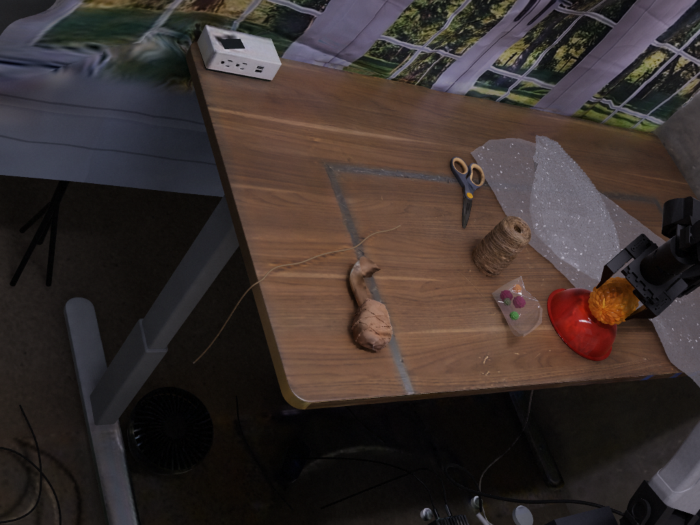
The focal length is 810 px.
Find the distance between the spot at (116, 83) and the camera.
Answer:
1.57 m
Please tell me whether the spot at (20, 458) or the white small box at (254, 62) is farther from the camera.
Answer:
The spot at (20, 458)
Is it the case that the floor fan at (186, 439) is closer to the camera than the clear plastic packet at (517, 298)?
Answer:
No
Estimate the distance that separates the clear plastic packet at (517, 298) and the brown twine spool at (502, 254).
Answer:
0.09 m
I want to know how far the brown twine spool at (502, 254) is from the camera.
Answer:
1.51 m
